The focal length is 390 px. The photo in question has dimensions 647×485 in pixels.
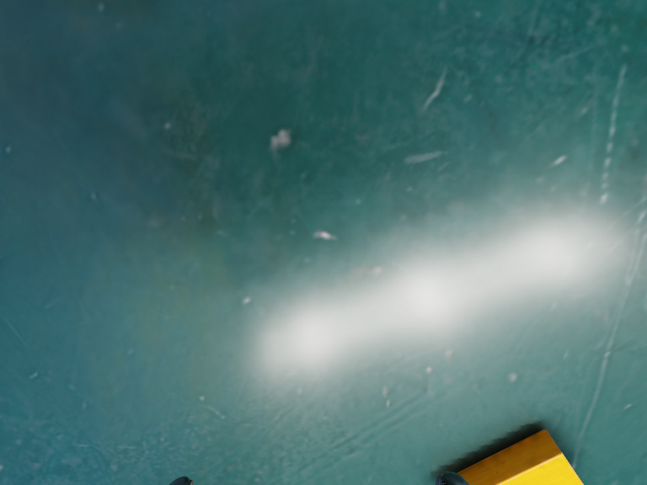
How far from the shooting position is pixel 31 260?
0.16 meters

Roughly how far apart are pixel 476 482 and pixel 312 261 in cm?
12.6

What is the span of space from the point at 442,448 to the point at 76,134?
0.20m

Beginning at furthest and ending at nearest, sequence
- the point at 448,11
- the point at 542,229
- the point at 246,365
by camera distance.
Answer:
the point at 246,365, the point at 542,229, the point at 448,11

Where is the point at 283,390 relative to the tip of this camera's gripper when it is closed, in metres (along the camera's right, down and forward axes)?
(-0.016, 0.009, 0.085)

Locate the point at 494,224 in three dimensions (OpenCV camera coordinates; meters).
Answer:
(0.066, -0.007, 0.150)

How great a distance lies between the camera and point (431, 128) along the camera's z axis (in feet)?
0.46

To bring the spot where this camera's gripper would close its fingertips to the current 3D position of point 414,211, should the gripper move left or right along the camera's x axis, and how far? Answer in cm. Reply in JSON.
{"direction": "right", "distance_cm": 3.7}

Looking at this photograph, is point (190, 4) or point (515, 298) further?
point (515, 298)

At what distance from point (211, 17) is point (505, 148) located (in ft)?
0.37

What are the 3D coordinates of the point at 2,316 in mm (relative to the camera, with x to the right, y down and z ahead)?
(-138, 32, 167)

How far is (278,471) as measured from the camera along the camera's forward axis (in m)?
0.19

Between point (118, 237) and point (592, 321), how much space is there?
196mm

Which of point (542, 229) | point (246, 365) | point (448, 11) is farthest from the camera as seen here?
point (246, 365)

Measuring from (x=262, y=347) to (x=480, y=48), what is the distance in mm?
142

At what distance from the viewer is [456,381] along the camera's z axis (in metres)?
0.17

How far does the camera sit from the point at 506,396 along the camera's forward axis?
0.566ft

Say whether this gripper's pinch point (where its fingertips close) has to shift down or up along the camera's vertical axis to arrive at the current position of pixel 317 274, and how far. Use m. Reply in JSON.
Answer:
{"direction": "up", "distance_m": 0.045}

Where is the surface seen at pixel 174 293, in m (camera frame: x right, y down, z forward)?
(-0.062, 0.021, 0.162)

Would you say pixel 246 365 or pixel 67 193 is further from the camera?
pixel 246 365

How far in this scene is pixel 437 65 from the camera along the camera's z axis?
5.26 inches

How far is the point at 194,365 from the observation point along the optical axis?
0.17m

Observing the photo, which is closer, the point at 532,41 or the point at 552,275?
the point at 532,41

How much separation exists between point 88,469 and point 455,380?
0.18 m

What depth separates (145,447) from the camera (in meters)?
0.19

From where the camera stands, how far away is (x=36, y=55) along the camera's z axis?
0.14 m

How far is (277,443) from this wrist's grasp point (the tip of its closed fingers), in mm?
103
